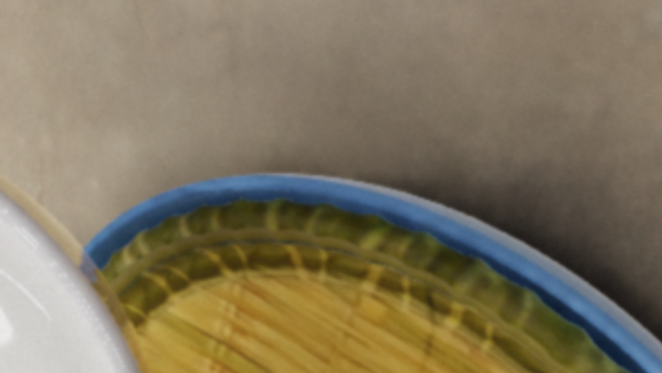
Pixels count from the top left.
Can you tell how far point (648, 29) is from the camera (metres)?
Estimated at 0.189 metres.
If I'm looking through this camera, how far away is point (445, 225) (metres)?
The depth is 0.183 metres.
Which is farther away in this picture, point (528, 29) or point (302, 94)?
It would be point (302, 94).
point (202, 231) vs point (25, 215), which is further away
Point (202, 231) is deeper.
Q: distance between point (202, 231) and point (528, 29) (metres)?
About 0.074 metres.
